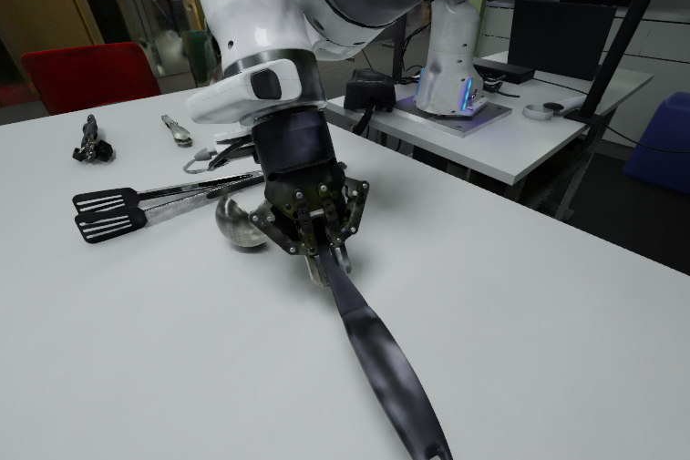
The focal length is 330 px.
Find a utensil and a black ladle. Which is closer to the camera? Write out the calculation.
Utensil: at (229, 222), depth ≈ 44.9 cm
Black ladle: at (382, 375), depth ≈ 24.9 cm
Compare the depths: 24.9 < 44.9
Answer: black ladle
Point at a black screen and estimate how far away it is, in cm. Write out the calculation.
Location: (558, 42)
Endpoints: (511, 31), (605, 44)
Span in pixels = √((605 − 511)² + (44 − 31)²) = 95 px
Actual span ≈ 33.3 cm
Depth = focal length × actual span ÷ span in pixels = 330 × 33.3 ÷ 95 = 115.7 cm
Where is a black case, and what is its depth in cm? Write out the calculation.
Location: (375, 84)
Endpoints: (343, 102), (396, 102)
Span in pixels = 396 − 343 = 53 px
Actual span ≈ 14.9 cm
Depth = focal length × actual span ÷ span in pixels = 330 × 14.9 ÷ 53 = 92.8 cm
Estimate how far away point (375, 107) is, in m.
0.91
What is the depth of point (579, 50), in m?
1.20
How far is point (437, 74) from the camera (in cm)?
81.6
